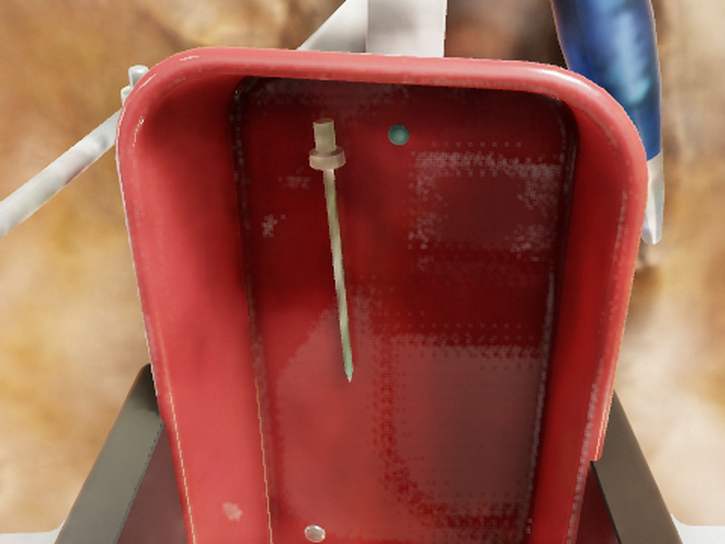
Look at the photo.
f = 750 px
how much further is the spot at pixel (249,451) than the spot at pixel (487,132) from the cam
(Unit: mm) Just the number.
25
What's the z-distance of the small beige rod at (322,159) from the camera, in mm? Just the number.
83
Estimate depth: the spot at pixel (198,408). (Unit: mm) Just the number.
91
please estimate depth for the spot at pixel (497,213)
(Unit: mm) Just the number.
86
Estimate the distance from the camera to the spot at pixel (262,43). (Unit: mm) Just the number.
107
I'm trying to tell which is farther from the camera, the spot at pixel (425,301) or the spot at pixel (91,431).
spot at pixel (91,431)
If you measured straight from the small beige rod at (322,159) to the spot at pixel (249,451) with a ruler, what would you get, in mm? Just the number.
46
